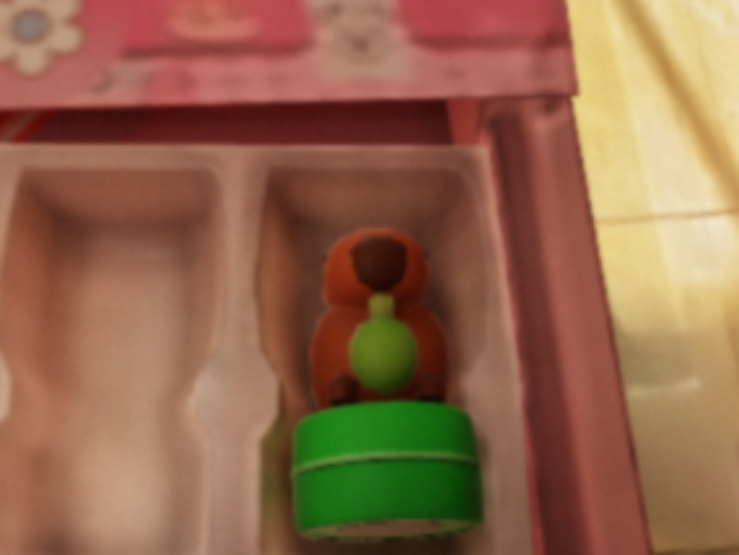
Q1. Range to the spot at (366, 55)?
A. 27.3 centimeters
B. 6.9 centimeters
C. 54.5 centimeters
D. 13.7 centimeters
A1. D. 13.7 centimeters

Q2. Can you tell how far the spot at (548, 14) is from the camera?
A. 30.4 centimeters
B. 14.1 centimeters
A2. B. 14.1 centimeters

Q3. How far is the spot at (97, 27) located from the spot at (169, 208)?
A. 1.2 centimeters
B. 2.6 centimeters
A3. B. 2.6 centimeters

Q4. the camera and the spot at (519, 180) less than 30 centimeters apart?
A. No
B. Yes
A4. B. Yes

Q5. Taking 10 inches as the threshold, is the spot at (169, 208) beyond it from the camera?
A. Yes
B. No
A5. B. No

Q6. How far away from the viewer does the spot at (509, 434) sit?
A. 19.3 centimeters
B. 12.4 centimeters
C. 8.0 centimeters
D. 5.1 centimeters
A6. B. 12.4 centimeters

